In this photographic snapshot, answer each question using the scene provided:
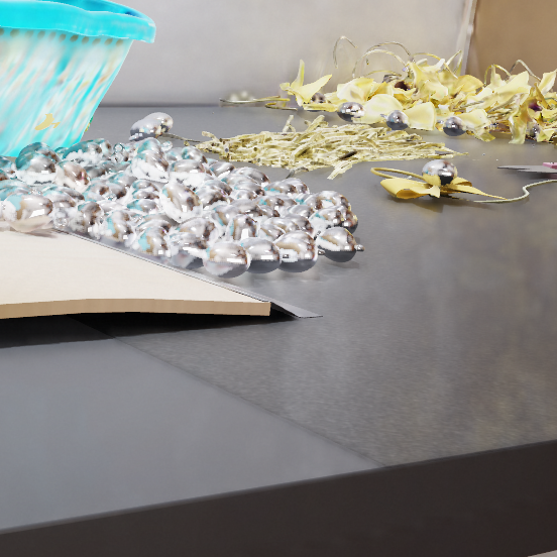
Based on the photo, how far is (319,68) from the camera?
109.8 cm

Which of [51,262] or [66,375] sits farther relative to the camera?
[51,262]

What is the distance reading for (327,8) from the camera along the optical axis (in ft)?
3.60

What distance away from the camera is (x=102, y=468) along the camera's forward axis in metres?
0.37

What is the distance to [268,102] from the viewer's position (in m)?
1.07

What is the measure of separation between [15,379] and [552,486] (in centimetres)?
14.0

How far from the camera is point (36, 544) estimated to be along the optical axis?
335mm

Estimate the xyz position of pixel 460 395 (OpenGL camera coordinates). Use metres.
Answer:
(0.050, -0.032, -0.464)

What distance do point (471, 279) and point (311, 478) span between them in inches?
9.86

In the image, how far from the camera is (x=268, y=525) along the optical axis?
0.38 m

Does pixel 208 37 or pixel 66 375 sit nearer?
pixel 66 375

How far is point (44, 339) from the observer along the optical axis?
1.538ft

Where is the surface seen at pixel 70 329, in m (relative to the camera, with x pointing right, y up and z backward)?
(-0.059, -0.014, -0.483)

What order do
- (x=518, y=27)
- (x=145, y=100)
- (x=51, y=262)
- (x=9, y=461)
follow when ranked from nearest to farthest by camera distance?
(x=9, y=461)
(x=51, y=262)
(x=145, y=100)
(x=518, y=27)

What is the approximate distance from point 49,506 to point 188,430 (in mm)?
66

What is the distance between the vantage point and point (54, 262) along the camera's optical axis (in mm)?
518

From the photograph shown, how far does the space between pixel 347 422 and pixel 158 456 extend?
62mm
